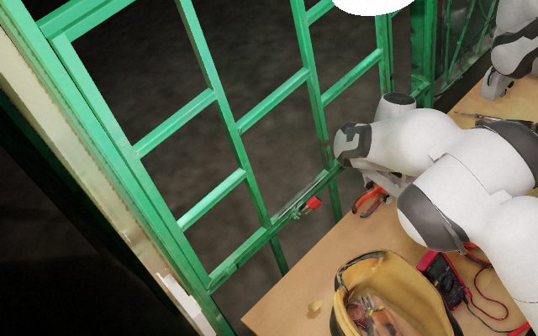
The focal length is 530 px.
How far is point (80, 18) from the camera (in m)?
0.716
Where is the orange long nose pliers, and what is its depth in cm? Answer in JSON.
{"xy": [377, 201], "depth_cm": 131.2}
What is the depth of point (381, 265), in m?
1.116
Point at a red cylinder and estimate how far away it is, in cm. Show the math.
Pixel: (313, 203)
Endpoints: (301, 214), (319, 198)
Apparent size = √((319 − 301)² + (214 − 198)²) = 24 px
Real size ≈ 6.3 cm
Distance = focal length × real size / apparent size = 530 × 6.3 / 24 = 139.1 cm
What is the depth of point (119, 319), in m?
2.285
